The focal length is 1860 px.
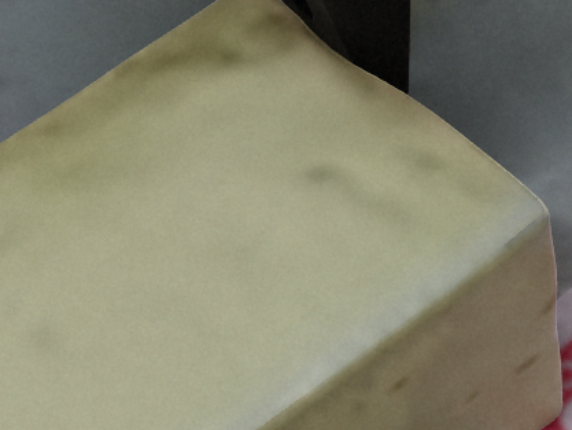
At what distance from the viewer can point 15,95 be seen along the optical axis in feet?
1.017

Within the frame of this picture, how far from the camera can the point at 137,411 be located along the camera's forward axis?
8.37 inches

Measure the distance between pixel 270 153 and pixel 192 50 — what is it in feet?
0.073

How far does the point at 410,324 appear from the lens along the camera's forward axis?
215mm

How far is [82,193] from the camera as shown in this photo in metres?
0.234

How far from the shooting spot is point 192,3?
1.041ft

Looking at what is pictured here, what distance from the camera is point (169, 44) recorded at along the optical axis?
0.247m

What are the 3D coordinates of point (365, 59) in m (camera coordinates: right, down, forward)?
(0.010, -0.020, 0.243)

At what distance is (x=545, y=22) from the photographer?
31.3cm

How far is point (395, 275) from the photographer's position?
0.217 m

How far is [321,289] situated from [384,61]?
1.60 inches

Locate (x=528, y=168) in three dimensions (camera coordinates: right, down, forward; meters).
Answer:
(0.039, -0.008, 0.300)

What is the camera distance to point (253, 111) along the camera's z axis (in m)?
0.236

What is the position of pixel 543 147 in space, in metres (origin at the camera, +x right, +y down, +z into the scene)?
(0.042, -0.011, 0.302)
